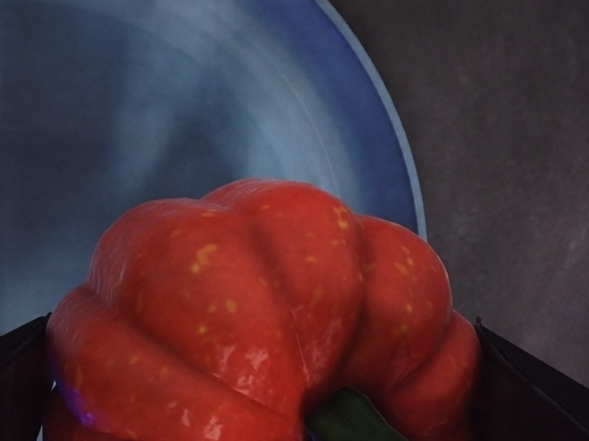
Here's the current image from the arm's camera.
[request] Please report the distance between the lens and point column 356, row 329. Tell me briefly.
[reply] Close to 0.104 m.
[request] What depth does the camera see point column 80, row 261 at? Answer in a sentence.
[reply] Point column 80, row 261 sits about 0.172 m away.
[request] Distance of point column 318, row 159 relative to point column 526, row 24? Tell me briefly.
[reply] Around 0.092 m, point to point.
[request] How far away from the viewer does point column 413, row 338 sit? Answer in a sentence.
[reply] The camera is 0.107 m from point column 413, row 338.
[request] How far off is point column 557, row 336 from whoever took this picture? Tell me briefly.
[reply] Somewhere near 0.243 m.
